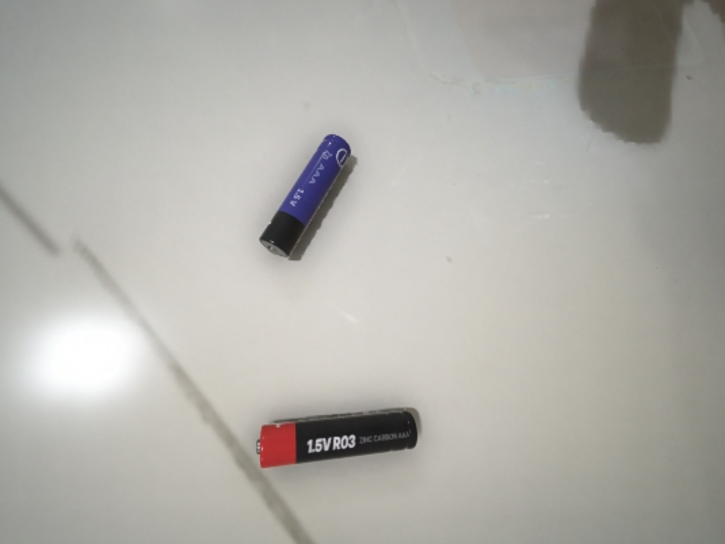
Q: Need depth of the blue battery seen at (282, 236) from the camera. No need to be exact. Tell me briefly.
A: In this image, the depth of the blue battery seen at (282, 236) is roughly 9cm.
Q: Distance, point (340, 426) to the blue battery seen at (282, 236)? No need to be exact. Tell me briefly.
A: The actual distance between point (340, 426) and the blue battery seen at (282, 236) is close to 5cm.
Q: How far is point (283, 254) from where the picture was taken? No need to be exact. Tell me briefly.
A: From where the picture was taken, point (283, 254) is about 10cm away.
Q: Find the distance between point (340, 426) and the camera. No need to be exact. Tell me briefly.
A: Point (340, 426) appears at a camera distance of 9cm.
Q: What's the depth to point (380, 414)? No need to be exact. Tell me briefly.
A: Seen from the camera, point (380, 414) lies at a depth of 9cm.
Q: distance from camera to point (290, 194)? No need to be exact. Tell me briefly.
A: The range from the camera to point (290, 194) is 10cm.
Q: What depth does the camera see point (311, 460) at? No need to be exact. Tell me briefly.
A: The distance from the camera to point (311, 460) is 9cm.
